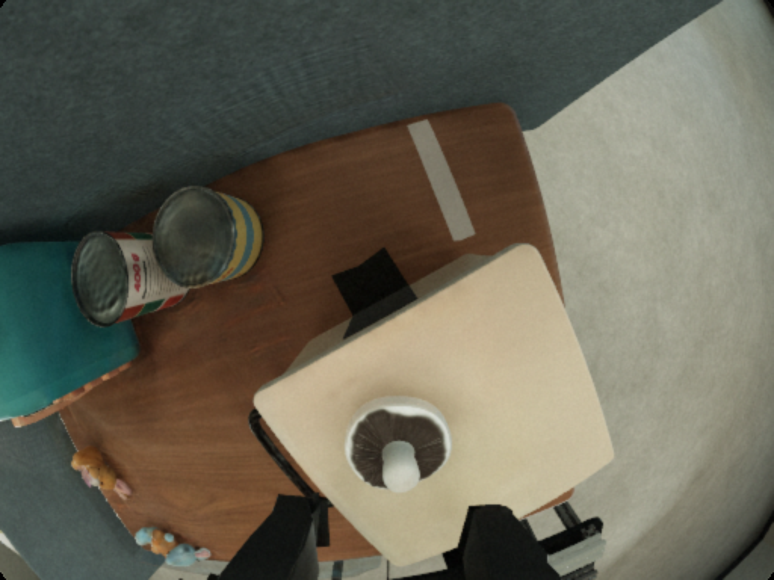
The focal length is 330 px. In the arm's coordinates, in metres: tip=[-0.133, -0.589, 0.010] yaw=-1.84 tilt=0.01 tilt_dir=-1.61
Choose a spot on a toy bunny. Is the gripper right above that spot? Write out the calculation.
Toy bunny: at (85, 461)
Where the gripper would land: (392, 477)
Error right in the picture ≈ -0.345 m
Error up in the picture ≈ -0.144 m, after correcting for the viewing angle (in raw pixels, the point is above the landing spot)
Picture right, in the arm's axes = (cos(yaw), sin(yaw)) = (cos(-1.84), sin(-1.84)) = (-0.266, -0.964)
Picture up, in the arm's axes = (-sin(yaw), cos(yaw)) = (0.964, -0.266)
Move = error right * picture right + error up * picture up = -0.345 * (-0.266, -0.964) + (-0.144) * (0.964, -0.266) = (-0.047, 0.371) m
New position = tip + move = (-0.133, -0.589) + (-0.047, 0.371) = (-0.180, -0.218) m
Length of the move = sqrt((-0.047)^2 + 0.371^2) = 0.374 m
Lined up (within 0.02 m)? 0.374 >= 0.02, so no
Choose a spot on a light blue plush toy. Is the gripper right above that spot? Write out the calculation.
Light blue plush toy: at (186, 558)
Where the gripper would land: (392, 477)
Error right in the picture ≈ -0.247 m
Error up in the picture ≈ -0.280 m
Picture right, in the arm's axes = (cos(yaw), sin(yaw)) = (cos(-1.84), sin(-1.84)) = (-0.266, -0.964)
Picture up, in the arm's axes = (-sin(yaw), cos(yaw)) = (0.964, -0.266)
Move = error right * picture right + error up * picture up = -0.247 * (-0.266, -0.964) + (-0.280) * (0.964, -0.266) = (-0.204, 0.313) m
New position = tip + move = (-0.133, -0.589) + (-0.204, 0.313) = (-0.337, -0.276) m
Length of the move = sqrt((-0.204)^2 + 0.313^2) = 0.374 m
Lined up (within 0.02 m)? 0.374 >= 0.02, so no
